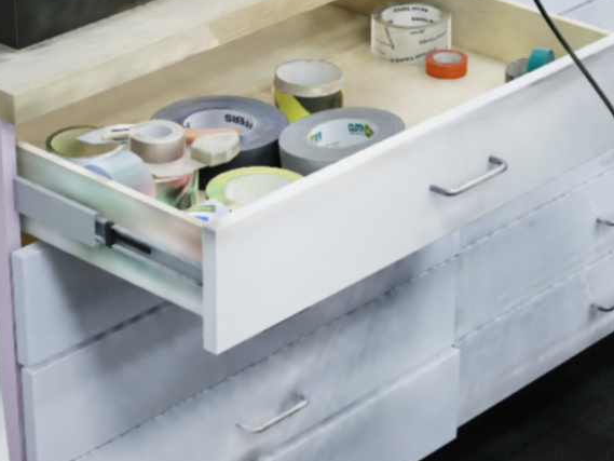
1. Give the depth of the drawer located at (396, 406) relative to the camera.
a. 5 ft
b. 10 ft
b.
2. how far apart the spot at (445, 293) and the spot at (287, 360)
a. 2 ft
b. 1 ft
b.
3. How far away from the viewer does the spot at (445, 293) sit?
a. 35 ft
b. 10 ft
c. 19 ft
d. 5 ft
b.
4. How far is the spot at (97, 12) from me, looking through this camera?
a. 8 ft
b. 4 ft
a.
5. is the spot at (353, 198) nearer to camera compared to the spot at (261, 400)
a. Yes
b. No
a.
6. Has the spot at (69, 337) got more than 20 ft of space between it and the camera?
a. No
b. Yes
a.
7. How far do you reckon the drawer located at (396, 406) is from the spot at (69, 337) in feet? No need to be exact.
2 ft
